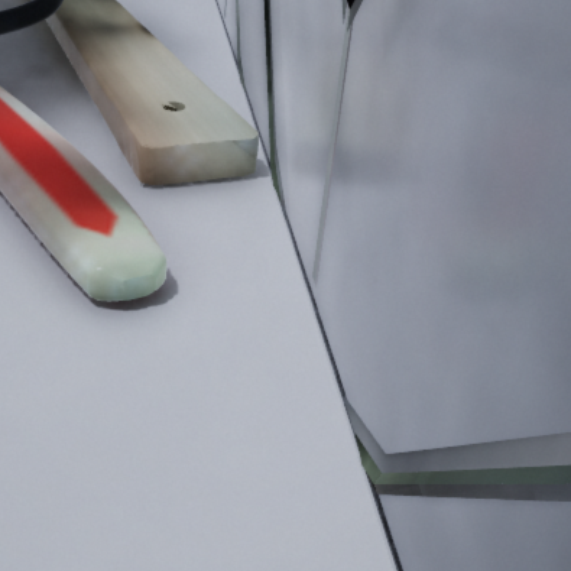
**Question:** Out of the red-striped white utensil at (138,265) and the wooden utensil at (178,129), which is closer in?
A. the wooden utensil
B. the red-striped white utensil
**Answer:** B

**Question:** I'd like to know the distance between the spot at (382,380) and the wooden utensil at (178,129).
A. 1.8 in
B. 3.4 in
**Answer:** B

**Question:** Quick one: depth of the spot at (542,406)?
A. 11.0 in
B. 1.3 in
C. 2.6 in
D. 5.4 in
**Answer:** C

**Question:** I'd like the distance from the camera to the spot at (382,380).
A. 1.0 in
B. 0.5 in
C. 2.1 in
D. 4.2 in
**Answer:** D

**Question:** Estimate the camera's range to the spot at (482,226).
A. 1.0 in
B. 5.3 in
C. 3.1 in
D. 1.8 in
**Answer:** C

